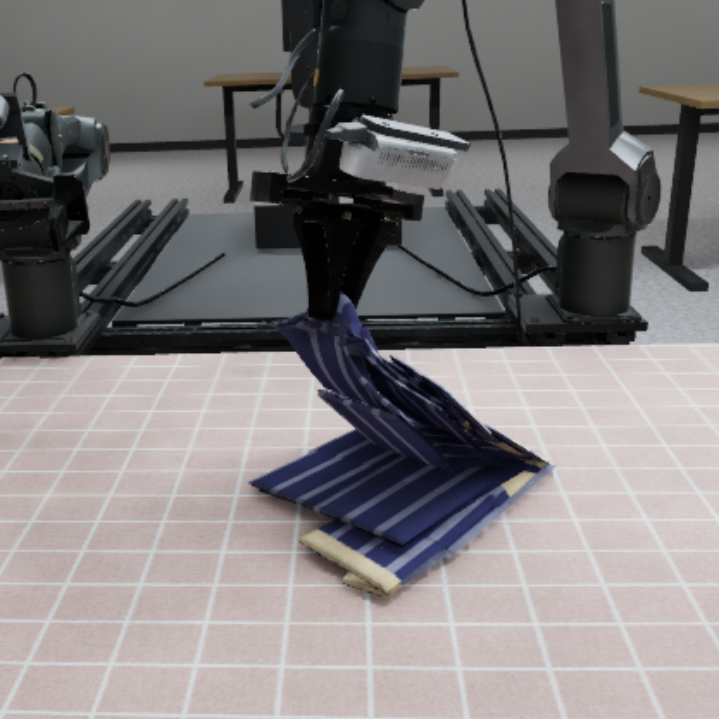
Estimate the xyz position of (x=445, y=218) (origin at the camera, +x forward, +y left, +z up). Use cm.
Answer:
(167.1, -15.0, 24.8)

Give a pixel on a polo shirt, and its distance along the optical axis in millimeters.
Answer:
(414, 456), 642 millimeters

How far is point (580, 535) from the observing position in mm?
623

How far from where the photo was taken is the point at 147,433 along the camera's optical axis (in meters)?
0.777

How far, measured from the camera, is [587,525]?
636 mm

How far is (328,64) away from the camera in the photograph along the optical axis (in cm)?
61.3

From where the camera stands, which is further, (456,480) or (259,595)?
(456,480)

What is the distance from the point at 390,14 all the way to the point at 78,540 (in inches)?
15.77

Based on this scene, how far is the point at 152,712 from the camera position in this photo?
1.506ft

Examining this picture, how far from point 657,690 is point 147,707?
0.851 ft

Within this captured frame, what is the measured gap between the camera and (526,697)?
47.4cm

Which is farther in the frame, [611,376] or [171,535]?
[611,376]

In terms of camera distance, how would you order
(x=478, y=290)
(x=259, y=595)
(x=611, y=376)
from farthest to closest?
(x=478, y=290) → (x=611, y=376) → (x=259, y=595)

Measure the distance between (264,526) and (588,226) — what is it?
1.681ft

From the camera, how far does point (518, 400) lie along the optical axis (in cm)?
83.9

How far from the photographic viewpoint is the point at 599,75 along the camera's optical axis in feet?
2.906

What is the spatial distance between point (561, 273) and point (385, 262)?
16.17 inches

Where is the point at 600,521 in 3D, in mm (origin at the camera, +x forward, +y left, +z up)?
(640, -162, -110)
